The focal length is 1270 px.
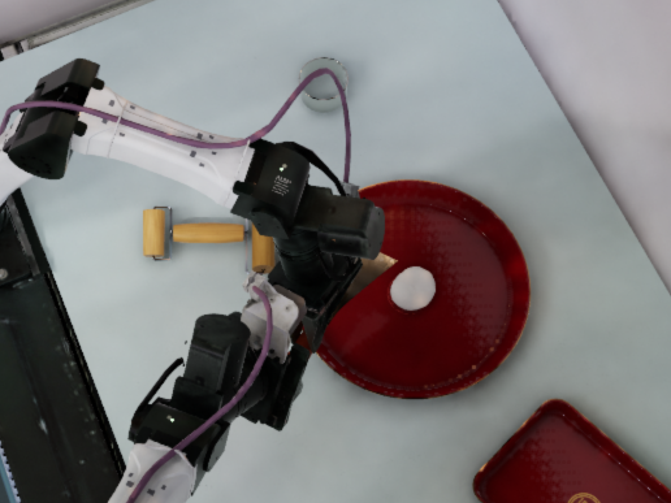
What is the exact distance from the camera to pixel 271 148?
51.68 inches

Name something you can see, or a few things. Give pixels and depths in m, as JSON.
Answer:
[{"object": "wooden double ended dough roller", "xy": [216, 235], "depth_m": 1.648}, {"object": "white dough", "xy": [420, 283], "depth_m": 1.636}]

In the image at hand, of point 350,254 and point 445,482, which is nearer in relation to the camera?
point 350,254

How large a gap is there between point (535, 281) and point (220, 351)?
565mm

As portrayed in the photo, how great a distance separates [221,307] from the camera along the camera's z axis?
1.638 metres

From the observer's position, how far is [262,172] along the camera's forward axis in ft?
4.269

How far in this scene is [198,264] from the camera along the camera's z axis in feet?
5.453

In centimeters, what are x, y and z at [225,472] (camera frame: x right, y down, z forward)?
(-13.5, 27.2, 155.0)

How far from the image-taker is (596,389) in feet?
5.236

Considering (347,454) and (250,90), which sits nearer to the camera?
(347,454)

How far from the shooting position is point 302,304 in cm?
133.7

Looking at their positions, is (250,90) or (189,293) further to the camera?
(250,90)

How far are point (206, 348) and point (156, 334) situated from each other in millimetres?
403

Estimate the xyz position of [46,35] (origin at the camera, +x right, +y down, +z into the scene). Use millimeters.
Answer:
(-429, -321, 1870)

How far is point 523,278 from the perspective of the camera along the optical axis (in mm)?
1628

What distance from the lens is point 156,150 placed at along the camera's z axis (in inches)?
50.48

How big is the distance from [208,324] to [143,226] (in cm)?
41.6

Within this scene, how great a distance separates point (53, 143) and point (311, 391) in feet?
1.633
